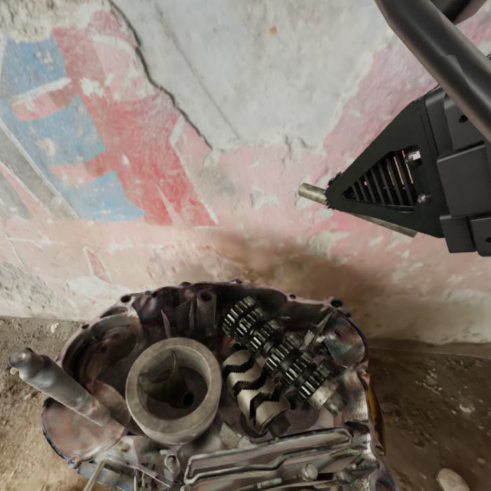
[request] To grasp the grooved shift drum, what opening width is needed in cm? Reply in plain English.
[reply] 3.4 cm, roughly.
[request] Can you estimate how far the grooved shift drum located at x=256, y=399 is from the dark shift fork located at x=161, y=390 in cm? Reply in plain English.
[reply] The distance is about 8.3 cm.
